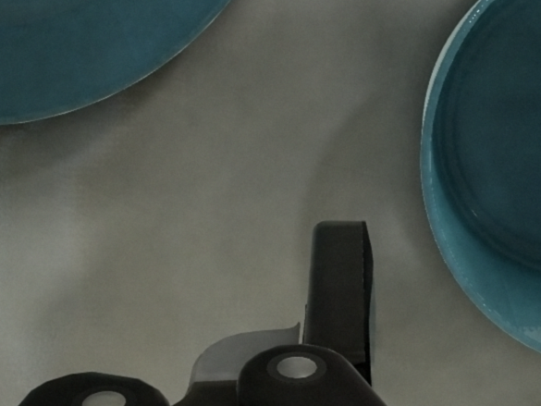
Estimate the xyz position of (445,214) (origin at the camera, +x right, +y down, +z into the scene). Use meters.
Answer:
(0.041, 0.003, 0.288)

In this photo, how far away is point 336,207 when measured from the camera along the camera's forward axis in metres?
0.314

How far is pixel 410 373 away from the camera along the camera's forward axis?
0.322 m

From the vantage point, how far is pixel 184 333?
0.319 m

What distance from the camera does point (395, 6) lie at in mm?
304

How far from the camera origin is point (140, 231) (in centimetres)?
31.4

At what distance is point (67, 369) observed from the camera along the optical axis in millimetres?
319

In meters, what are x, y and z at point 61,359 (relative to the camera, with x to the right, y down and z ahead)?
(-0.053, 0.040, 0.319)

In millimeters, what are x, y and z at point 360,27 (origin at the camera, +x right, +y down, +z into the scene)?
(22, -43, 305)

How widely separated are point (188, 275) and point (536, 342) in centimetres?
9.3

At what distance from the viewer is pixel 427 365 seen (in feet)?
1.055

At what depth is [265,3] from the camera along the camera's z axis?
304 millimetres

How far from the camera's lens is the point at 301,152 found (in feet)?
1.021
